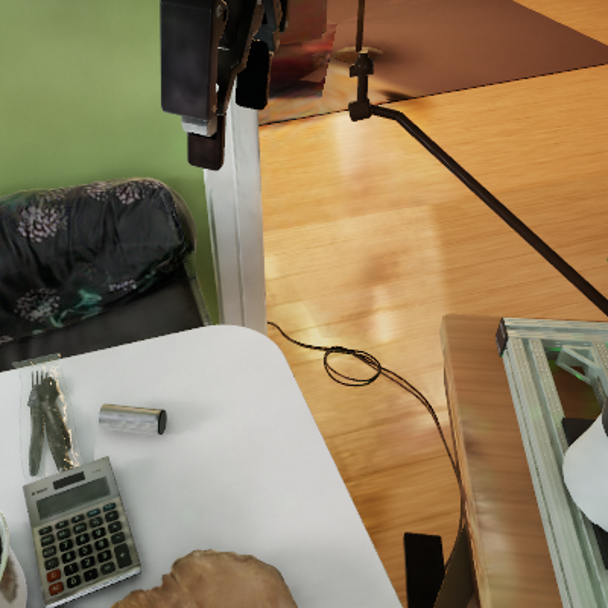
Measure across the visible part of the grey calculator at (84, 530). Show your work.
Real size ≈ 10.2 cm
Endpoints: (35, 545), (127, 517)
Apparent size = √((127 − 35)² + (545 − 517)²) = 96 px
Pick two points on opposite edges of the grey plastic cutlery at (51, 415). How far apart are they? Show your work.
Real size ≈ 6.9 cm
Endpoints: (19, 423), (72, 411)
Apparent size = √((72 − 19)² + (423 − 411)²) = 54 px
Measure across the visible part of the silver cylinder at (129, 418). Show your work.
Real size ≈ 8.5 cm
Endpoints: (98, 415), (165, 422)
Apparent size = √((165 − 98)² + (422 − 415)²) = 67 px
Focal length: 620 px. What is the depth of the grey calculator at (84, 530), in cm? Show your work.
Distance from the camera = focal length × real size ÷ apparent size = 620 × 10.2 ÷ 96 = 65.9 cm
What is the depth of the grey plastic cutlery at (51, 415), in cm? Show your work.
Distance from the camera = focal length × real size ÷ apparent size = 620 × 6.9 ÷ 54 = 79.2 cm
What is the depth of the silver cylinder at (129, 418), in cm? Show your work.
Distance from the camera = focal length × real size ÷ apparent size = 620 × 8.5 ÷ 67 = 78.7 cm
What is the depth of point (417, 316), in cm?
198.7
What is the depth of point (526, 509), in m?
0.655
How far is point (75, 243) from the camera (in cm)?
121.7
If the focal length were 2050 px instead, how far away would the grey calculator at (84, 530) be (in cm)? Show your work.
Distance from the camera = focal length × real size ÷ apparent size = 2050 × 10.2 ÷ 96 = 217.8 cm
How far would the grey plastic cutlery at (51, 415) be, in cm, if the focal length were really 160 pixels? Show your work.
Distance from the camera = focal length × real size ÷ apparent size = 160 × 6.9 ÷ 54 = 20.4 cm
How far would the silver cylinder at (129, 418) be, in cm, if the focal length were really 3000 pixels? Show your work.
Distance from the camera = focal length × real size ÷ apparent size = 3000 × 8.5 ÷ 67 = 380.6 cm
